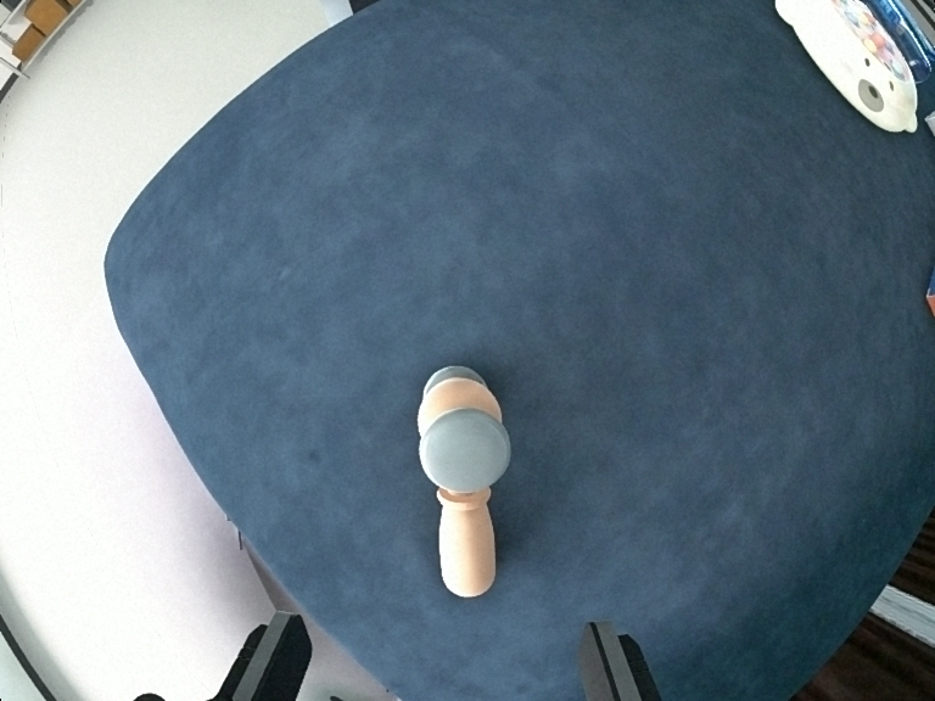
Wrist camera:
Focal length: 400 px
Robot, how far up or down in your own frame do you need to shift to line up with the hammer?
Moving 4.4 cm up aligns it.

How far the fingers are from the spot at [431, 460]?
Distance is 5.9 cm.

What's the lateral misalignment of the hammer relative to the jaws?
Approximately 0.7 cm right.

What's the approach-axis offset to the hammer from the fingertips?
Roughly 4.3 cm ahead of the tips.

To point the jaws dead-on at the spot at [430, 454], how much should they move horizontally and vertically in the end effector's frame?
Adjust 0.5 cm left and 4.3 cm up.

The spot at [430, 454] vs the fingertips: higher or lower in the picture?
The spot at [430, 454] is higher in the picture.

